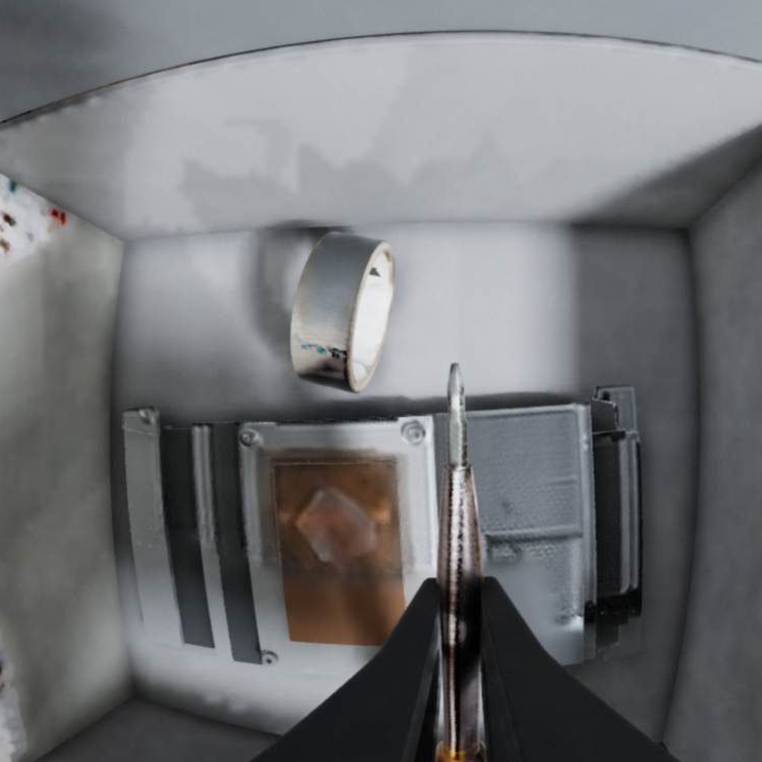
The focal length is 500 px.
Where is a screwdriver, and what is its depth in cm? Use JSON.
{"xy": [463, 639], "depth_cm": 9.1}
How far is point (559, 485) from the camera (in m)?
0.147
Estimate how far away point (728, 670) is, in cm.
10.9
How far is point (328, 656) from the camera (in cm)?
14.0
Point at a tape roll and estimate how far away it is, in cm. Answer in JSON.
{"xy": [345, 328], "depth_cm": 12.6}
